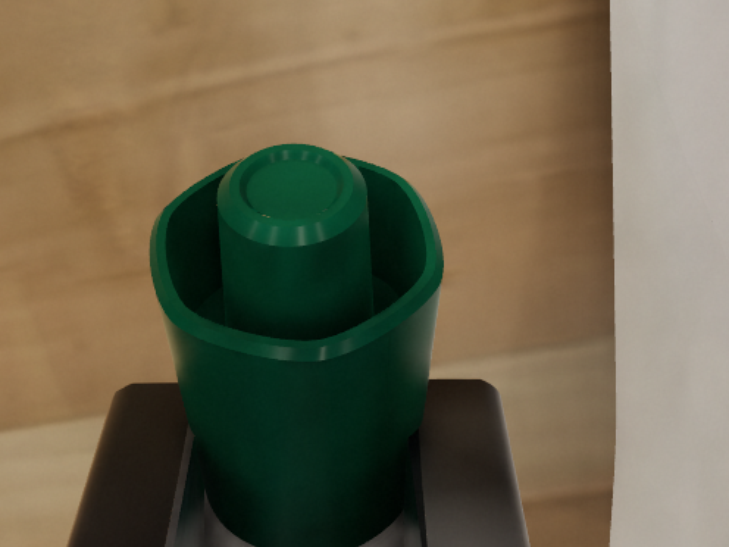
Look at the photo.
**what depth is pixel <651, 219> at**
19.5 cm

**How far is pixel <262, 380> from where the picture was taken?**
9.0 cm

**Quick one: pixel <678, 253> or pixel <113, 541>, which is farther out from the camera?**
pixel <678, 253>

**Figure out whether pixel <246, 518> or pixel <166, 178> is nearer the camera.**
pixel <246, 518>

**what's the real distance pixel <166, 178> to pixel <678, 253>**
7.9 cm

